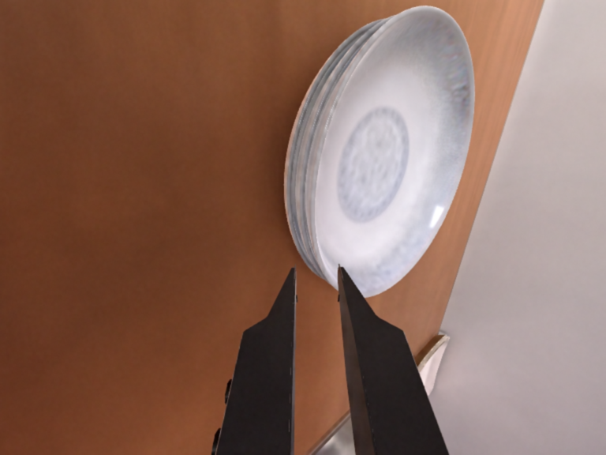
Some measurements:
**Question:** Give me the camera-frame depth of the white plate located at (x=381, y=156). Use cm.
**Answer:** 21.2cm

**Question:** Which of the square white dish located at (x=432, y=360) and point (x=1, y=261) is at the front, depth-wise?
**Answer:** point (x=1, y=261)

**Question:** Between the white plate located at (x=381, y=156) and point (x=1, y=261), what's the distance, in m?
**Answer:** 0.235m

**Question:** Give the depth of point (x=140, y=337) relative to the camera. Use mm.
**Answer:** 163mm

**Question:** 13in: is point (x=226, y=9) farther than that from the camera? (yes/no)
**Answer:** no

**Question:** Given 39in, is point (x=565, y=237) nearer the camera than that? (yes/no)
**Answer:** yes

